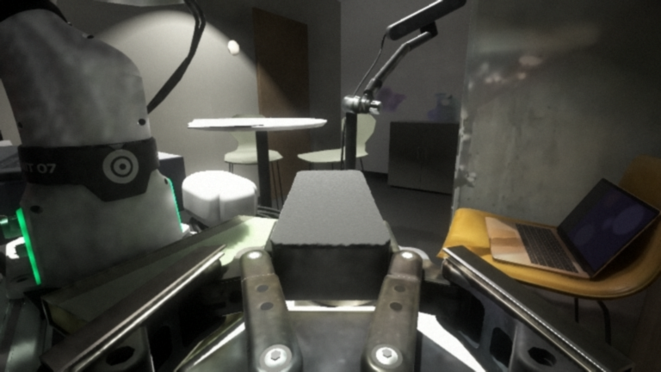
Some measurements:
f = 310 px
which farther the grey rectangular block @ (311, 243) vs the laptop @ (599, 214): The laptop
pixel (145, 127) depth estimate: 33.5 cm
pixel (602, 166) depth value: 100.5 cm
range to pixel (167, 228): 36.6 cm
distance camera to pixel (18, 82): 26.4 cm
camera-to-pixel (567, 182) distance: 106.5 cm
